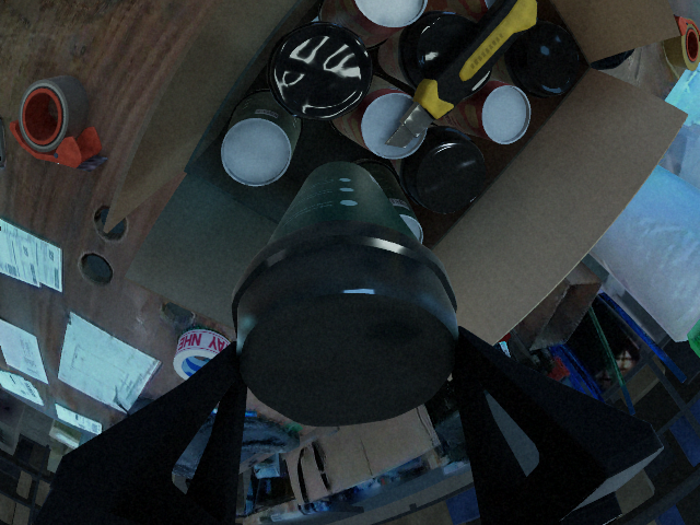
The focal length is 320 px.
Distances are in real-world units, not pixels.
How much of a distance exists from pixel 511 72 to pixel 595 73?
106 millimetres

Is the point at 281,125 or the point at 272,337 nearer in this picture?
the point at 272,337

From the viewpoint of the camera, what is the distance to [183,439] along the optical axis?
0.062 metres

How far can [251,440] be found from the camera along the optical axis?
70.4cm

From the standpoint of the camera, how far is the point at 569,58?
0.218m

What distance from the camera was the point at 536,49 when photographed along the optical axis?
0.213m

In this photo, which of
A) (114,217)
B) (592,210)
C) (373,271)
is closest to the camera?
(373,271)

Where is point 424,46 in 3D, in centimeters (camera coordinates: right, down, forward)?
(5.8, -16.7, 20.8)

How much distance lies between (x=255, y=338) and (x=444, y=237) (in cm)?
27.0

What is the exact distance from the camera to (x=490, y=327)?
25.7 centimetres

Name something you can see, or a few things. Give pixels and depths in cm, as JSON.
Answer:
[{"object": "white paper sheet", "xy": [103, 371], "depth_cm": 54.2}, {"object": "tape dispenser", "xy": [58, 138], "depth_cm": 25.4}]

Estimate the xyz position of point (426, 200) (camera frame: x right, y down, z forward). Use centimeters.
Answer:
(6.9, -5.6, 28.5)

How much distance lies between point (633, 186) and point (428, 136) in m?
0.187

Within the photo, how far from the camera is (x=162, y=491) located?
0.158ft

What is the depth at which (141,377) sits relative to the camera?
56.9cm

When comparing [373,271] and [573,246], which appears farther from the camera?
[573,246]

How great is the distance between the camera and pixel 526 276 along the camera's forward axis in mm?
246

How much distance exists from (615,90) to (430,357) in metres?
0.326
